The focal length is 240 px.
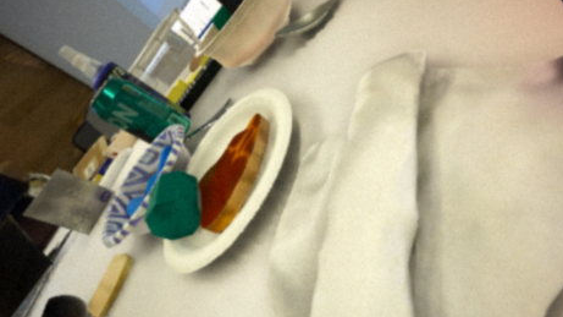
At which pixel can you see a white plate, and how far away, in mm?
(211, 146), 241 mm

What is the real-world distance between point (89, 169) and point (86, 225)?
2.243ft

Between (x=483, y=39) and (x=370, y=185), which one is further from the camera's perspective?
(x=483, y=39)

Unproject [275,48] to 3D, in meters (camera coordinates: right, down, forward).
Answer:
(-0.008, -0.131, 0.289)

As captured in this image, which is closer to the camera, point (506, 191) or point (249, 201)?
point (506, 191)

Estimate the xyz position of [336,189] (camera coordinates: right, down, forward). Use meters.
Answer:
(0.020, 0.011, 0.088)

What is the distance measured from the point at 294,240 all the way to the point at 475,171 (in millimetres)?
71

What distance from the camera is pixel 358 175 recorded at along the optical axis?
0.278 ft

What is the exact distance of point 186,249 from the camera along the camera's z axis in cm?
16.4

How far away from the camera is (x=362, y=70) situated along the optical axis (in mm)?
150

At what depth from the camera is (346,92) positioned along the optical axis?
0.150m

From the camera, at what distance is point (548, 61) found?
64mm

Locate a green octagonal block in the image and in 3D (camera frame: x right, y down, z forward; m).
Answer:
(170, 198), at (-0.079, 0.029, 0.166)

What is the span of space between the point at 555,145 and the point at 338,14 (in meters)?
0.199

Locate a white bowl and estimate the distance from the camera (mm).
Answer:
(243, 32), 255 mm

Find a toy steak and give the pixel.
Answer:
[233,174]

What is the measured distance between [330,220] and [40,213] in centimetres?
71.0

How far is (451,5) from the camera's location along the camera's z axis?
126mm

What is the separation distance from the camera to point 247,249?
13.9 cm

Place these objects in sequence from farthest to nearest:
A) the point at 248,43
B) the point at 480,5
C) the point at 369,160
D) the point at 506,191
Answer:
the point at 248,43, the point at 480,5, the point at 369,160, the point at 506,191

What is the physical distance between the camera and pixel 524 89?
67 mm
